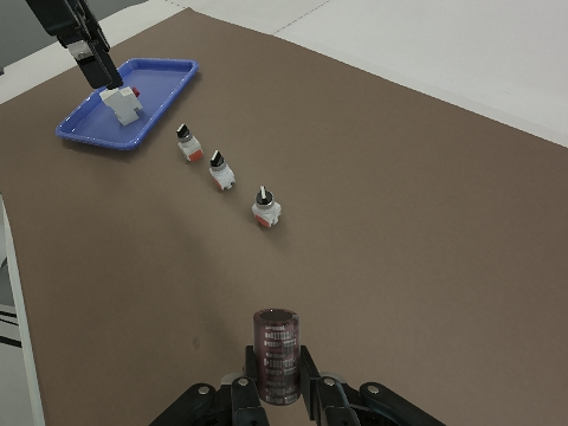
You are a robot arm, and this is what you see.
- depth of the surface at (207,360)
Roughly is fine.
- Close to 11 inches.
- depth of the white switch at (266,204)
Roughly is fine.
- Close to 13 inches.
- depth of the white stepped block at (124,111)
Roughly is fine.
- Close to 20 inches.
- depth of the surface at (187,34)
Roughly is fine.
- Close to 30 inches.
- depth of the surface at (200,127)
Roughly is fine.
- Close to 20 inches.
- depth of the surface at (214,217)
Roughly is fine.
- Close to 15 inches.
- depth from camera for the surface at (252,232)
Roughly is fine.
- It's about 15 inches away.
